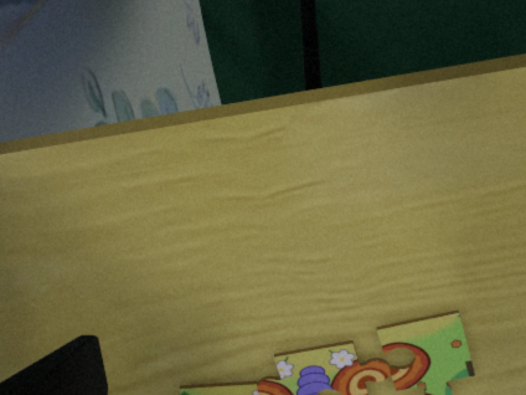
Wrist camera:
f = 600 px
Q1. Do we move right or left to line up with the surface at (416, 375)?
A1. right

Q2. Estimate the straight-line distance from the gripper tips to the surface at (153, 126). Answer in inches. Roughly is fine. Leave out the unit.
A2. 7

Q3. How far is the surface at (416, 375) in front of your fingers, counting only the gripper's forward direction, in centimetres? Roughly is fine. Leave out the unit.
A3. 16

